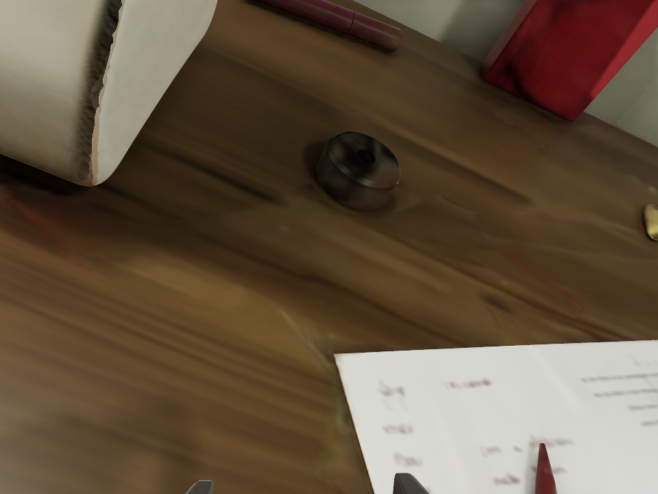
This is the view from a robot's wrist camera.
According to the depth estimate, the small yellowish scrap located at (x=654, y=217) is 40 centimetres from the camera.
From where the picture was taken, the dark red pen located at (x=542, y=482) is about 21 centimetres away.
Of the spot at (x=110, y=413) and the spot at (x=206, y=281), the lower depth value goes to the spot at (x=110, y=413).
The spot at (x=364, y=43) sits 41 centimetres from the camera.
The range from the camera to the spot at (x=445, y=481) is 21 centimetres.
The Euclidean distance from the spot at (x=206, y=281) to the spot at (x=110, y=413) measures 6 centimetres.
